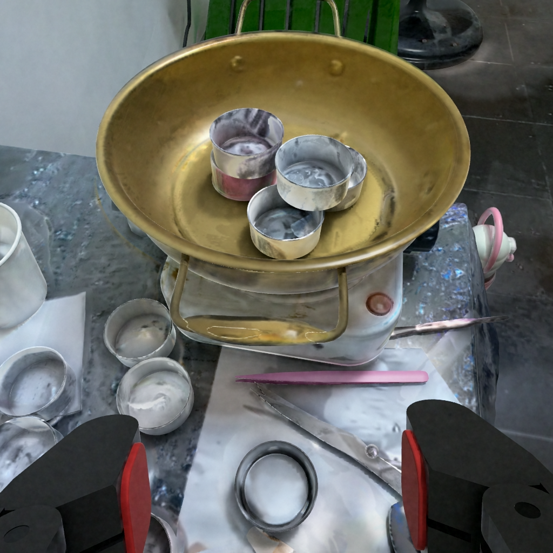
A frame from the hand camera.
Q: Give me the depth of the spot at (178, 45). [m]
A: 0.992
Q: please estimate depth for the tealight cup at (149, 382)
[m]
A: 0.265
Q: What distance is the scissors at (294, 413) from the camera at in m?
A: 0.249
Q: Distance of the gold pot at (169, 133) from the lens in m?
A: 0.282
